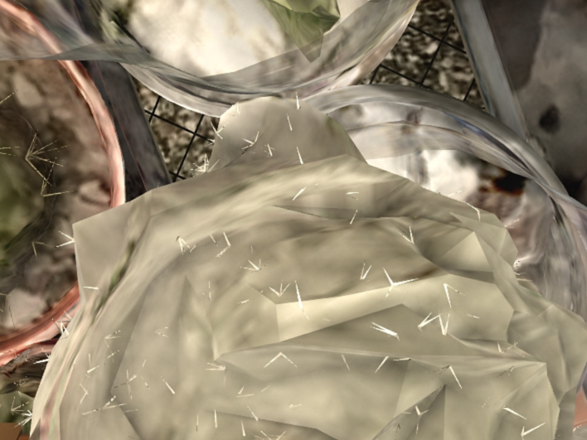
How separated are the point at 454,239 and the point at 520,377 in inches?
0.66

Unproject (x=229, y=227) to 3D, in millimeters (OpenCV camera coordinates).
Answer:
(-8, 1, 93)

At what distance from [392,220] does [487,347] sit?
0.02 m

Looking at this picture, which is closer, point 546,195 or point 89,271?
point 89,271

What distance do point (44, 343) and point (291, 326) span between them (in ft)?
0.46

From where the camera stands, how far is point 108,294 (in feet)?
0.28

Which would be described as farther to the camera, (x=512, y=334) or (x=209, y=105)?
(x=209, y=105)

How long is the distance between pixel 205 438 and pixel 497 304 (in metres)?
0.04

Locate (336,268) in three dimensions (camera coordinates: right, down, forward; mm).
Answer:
(5, 5, 83)

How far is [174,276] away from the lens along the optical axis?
95 mm

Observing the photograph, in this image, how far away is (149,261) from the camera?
0.293ft

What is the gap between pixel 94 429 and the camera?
0.09 meters

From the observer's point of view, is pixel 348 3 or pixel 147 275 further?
pixel 348 3

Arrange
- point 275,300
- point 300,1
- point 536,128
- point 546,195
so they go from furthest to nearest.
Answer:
point 536,128 → point 546,195 → point 300,1 → point 275,300

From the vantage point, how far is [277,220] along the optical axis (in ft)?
0.30

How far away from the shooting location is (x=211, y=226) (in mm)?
91

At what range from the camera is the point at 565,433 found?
99mm

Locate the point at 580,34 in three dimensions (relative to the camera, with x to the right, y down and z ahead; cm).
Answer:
(9.3, -6.0, 24.5)

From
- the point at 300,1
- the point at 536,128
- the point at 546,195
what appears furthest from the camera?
the point at 536,128

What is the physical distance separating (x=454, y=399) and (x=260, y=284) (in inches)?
0.94

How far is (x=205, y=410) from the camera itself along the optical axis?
88mm

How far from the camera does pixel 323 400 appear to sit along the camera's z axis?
0.08m

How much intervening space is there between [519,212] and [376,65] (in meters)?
0.05
